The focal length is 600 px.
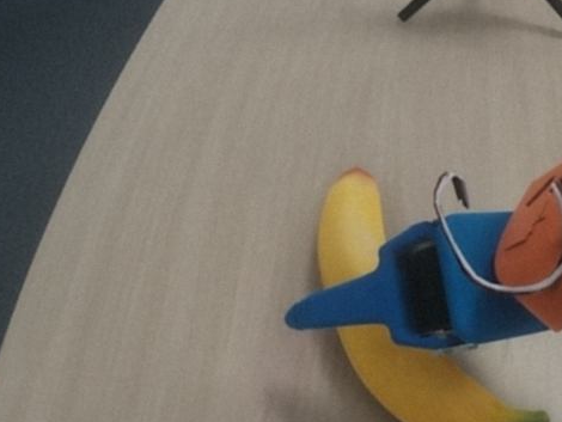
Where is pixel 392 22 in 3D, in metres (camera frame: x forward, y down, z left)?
(0.473, -0.157, -0.086)

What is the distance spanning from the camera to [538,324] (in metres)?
0.204

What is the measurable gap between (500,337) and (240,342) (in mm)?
157

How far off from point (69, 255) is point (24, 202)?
1.254 metres

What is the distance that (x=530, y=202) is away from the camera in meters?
0.204

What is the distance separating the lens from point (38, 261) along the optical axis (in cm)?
38.1

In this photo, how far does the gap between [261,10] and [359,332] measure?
1.117 ft

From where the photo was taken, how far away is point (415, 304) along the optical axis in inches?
8.70

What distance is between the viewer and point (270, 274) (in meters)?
0.341

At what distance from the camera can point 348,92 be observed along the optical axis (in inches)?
16.73

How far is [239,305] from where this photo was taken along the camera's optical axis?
1.089 ft

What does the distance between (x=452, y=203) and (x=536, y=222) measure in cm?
17.3

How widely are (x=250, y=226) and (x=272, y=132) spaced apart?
0.080m

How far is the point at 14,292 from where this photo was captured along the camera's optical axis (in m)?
1.331

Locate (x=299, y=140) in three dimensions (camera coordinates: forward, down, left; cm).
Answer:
(40.3, -4.7, -1.2)

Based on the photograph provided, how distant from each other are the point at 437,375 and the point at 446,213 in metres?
0.124

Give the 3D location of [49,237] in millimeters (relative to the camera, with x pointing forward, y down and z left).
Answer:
(392, 13, 159)

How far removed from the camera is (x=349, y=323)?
0.235m
